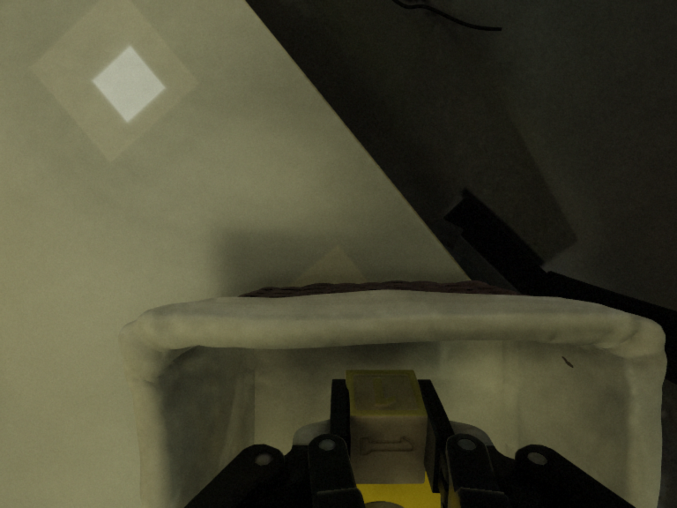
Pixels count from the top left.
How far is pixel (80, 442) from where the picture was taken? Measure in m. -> Approx. 0.234 m.
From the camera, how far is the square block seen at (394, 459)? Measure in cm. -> Approx. 14.4 cm.
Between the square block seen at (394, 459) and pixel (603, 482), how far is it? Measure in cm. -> Approx. 8.2 cm.
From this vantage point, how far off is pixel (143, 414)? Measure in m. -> Approx. 0.136 m.
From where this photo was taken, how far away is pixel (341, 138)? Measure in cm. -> Approx. 21.3 cm.
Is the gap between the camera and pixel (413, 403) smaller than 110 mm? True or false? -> False.
